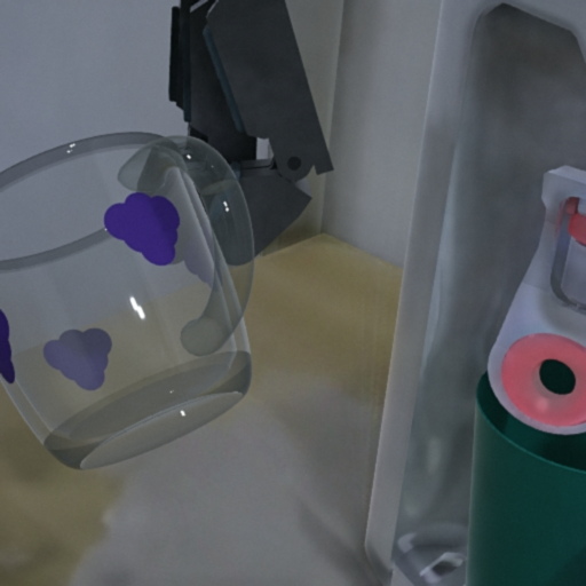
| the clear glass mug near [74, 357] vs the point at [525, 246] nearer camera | clear glass mug near [74, 357] |
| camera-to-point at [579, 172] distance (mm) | 373 |
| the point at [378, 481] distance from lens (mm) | 509 |
